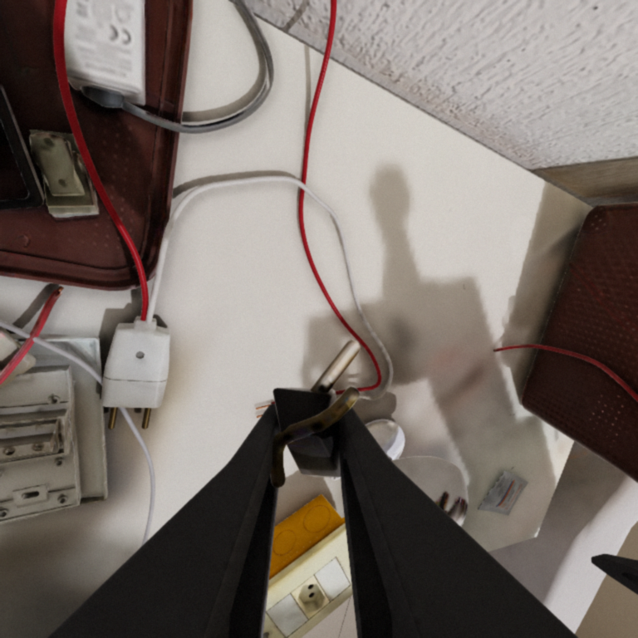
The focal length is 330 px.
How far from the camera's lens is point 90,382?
201mm

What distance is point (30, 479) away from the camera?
0.644 feet

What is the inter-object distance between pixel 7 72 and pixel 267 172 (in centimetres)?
13.2

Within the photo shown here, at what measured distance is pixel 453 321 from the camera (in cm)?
33.0

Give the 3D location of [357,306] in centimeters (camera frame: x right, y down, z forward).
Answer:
(3.2, -1.0, 27.4)

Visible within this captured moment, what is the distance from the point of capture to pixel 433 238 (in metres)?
0.293

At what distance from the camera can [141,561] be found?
47 millimetres

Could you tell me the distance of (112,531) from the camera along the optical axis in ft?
0.775

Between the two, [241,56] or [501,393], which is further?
[501,393]

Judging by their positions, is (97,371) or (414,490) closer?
(414,490)

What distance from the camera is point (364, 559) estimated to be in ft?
0.271

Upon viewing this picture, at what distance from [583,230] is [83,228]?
0.466m

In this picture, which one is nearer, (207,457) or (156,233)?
(156,233)

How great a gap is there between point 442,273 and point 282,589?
0.960ft

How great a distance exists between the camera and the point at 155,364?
20.3cm

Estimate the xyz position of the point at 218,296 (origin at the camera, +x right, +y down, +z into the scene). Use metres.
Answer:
(-0.069, -0.016, 0.227)

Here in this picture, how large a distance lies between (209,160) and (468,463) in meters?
0.424
